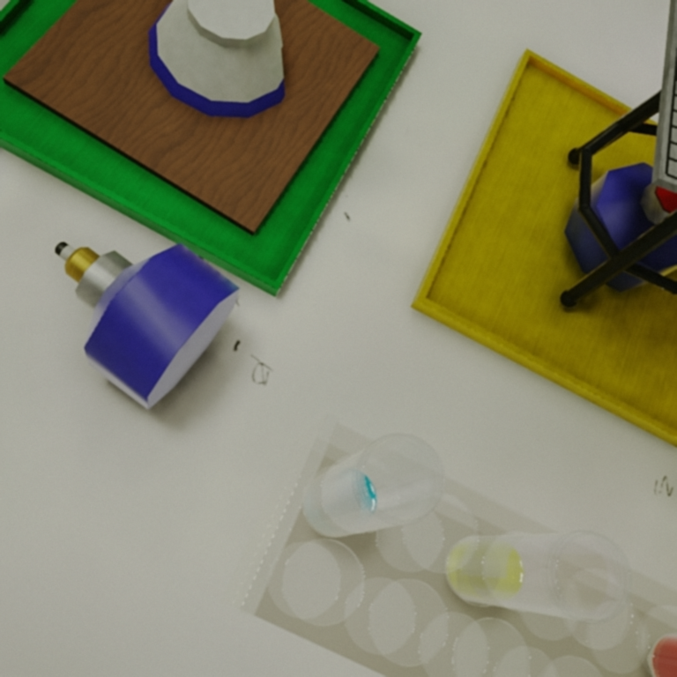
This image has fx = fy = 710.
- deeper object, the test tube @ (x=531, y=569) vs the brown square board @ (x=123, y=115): brown square board
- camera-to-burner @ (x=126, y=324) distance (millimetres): 289
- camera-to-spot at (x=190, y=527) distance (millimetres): 330
